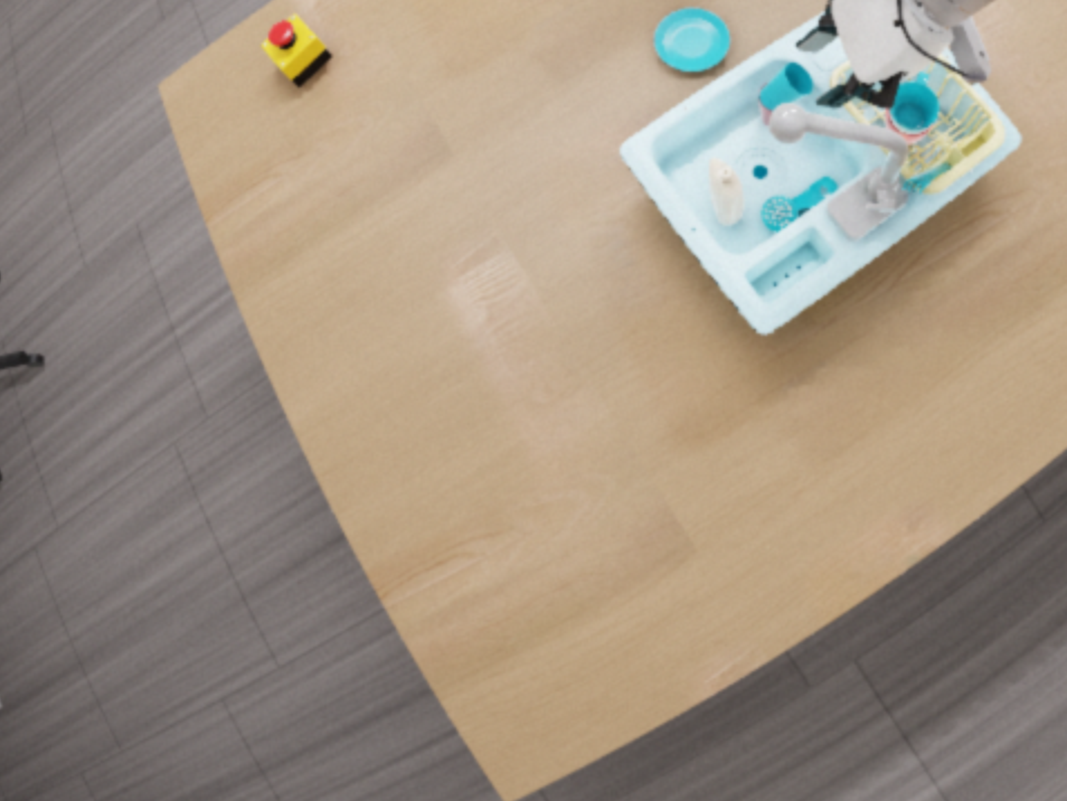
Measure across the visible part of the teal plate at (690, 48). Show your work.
Real size ≈ 9.9 cm
Opposite edges: (653, 40), (729, 40)
Size in pixels = 729 − 653 = 76 px
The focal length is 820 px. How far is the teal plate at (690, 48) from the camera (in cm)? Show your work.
Distance from the camera = focal length × real size ÷ size in pixels = 820 × 9.9 ÷ 76 = 106.8 cm
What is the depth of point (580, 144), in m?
1.015
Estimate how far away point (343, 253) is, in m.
1.012
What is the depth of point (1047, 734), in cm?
142.1
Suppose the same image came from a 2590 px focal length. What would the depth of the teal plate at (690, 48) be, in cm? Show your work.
Distance from the camera = focal length × real size ÷ size in pixels = 2590 × 9.9 ÷ 76 = 337.4 cm
